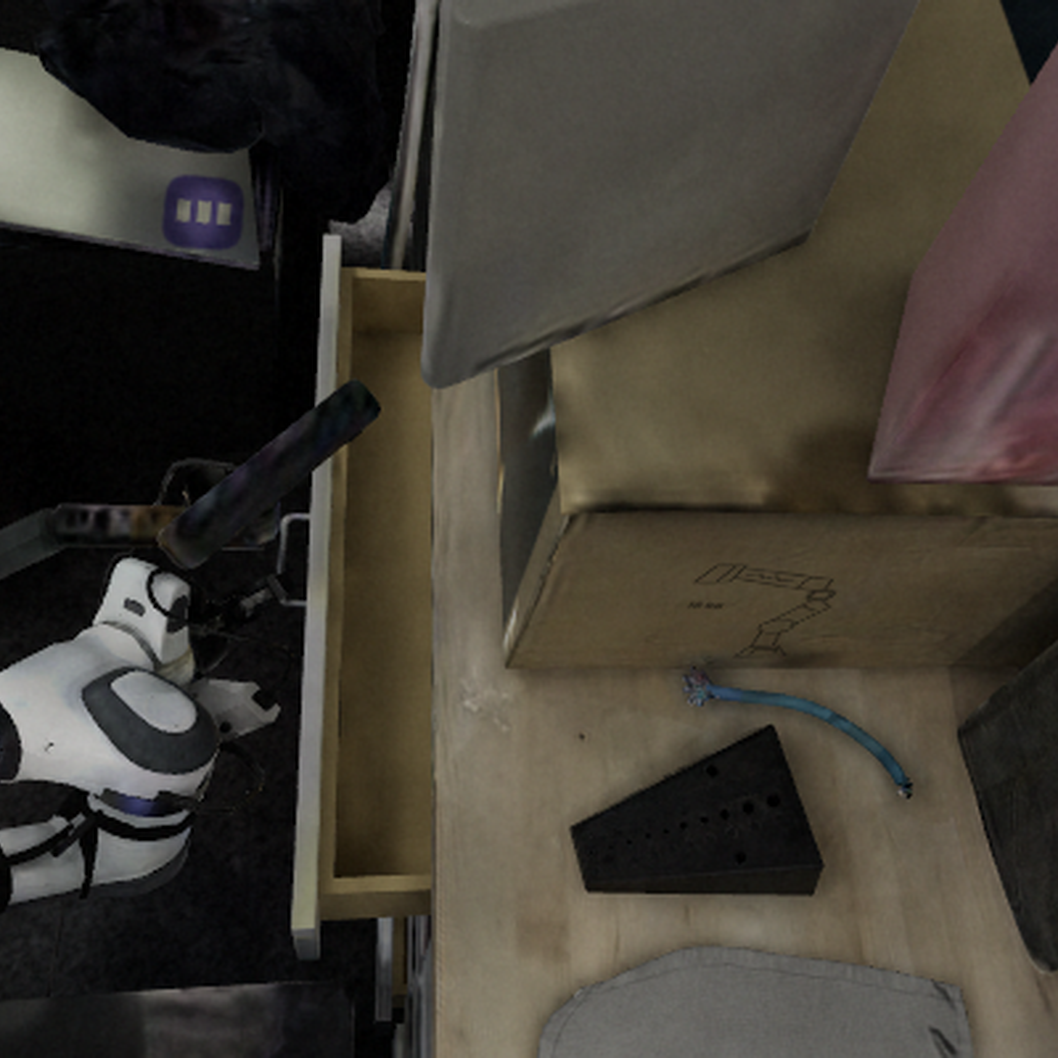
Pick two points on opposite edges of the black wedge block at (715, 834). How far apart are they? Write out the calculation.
True span ≈ 19.7 cm
Edges: (584, 882), (803, 804)
Apparent span = √((803 - 584)² + (882 - 804)²) = 232 px
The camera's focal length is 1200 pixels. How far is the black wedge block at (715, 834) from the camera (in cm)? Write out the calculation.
Depth = focal length · true span / apparent span = 1200 · 19.7 / 232 = 101.9 cm
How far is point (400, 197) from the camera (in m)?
1.343
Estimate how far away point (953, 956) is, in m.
1.031
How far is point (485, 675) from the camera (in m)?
1.073
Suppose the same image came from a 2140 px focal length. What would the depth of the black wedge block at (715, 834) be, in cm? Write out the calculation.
Depth = focal length · true span / apparent span = 2140 · 19.7 / 232 = 181.7 cm
